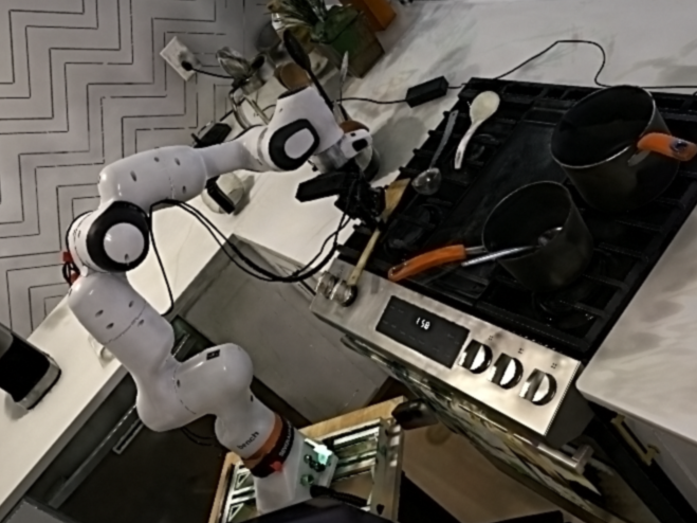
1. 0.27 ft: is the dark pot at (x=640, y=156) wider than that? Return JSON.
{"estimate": true}
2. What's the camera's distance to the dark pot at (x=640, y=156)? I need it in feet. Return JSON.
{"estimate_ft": 4.4}
